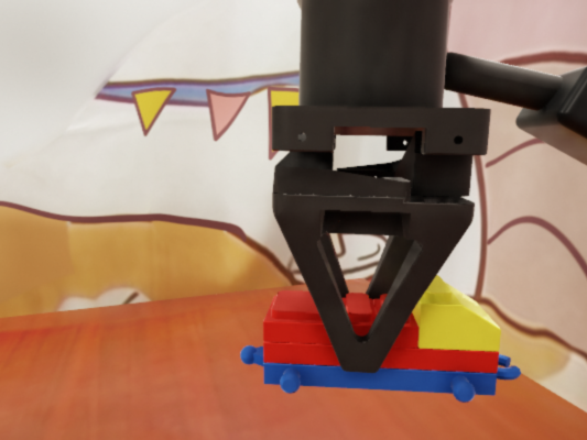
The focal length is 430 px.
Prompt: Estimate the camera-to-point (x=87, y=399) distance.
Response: Around 32.7 cm

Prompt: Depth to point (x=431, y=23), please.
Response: Around 14.3 cm

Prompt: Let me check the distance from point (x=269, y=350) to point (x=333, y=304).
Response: Around 3.7 cm

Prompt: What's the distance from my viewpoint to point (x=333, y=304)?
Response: Around 16.1 cm

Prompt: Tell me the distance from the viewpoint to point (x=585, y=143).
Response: Around 15.4 cm

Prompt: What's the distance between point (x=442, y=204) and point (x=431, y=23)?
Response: Around 6.2 cm

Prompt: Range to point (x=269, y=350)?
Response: Around 17.7 cm

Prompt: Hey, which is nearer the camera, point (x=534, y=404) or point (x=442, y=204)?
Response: Point (x=442, y=204)

